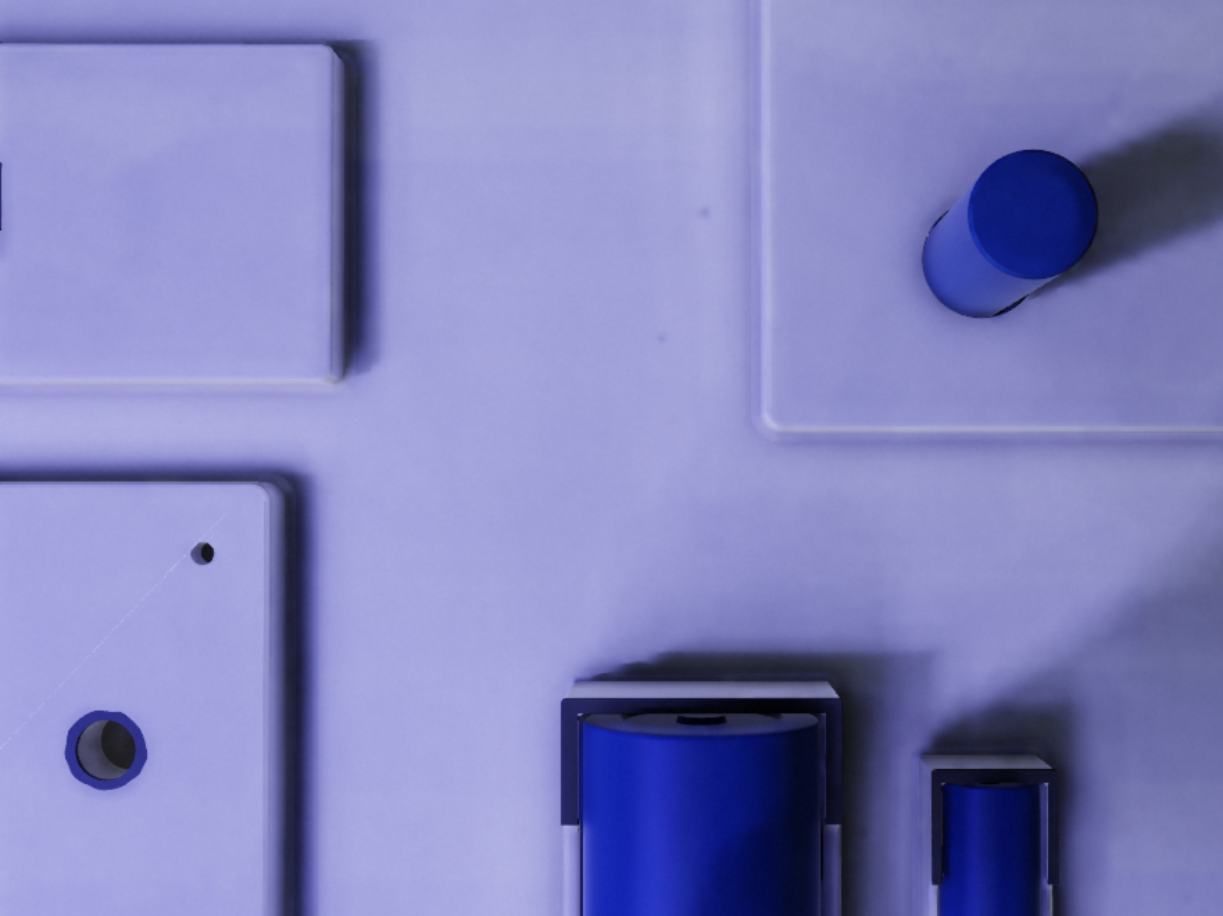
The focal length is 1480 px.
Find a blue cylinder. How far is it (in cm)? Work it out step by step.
Position in the image: (969, 247)
Endpoints: (966, 190), (1053, 278)
Apparent size = √((1053 − 966)² + (278 − 190)²) = 124 px
Real size ≈ 1.5 cm
Distance = focal length × real size ÷ apparent size = 1480 × 1.5 ÷ 124 = 17.9 cm
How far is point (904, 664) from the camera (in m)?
0.23
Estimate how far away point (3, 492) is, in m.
0.22
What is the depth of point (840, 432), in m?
0.23
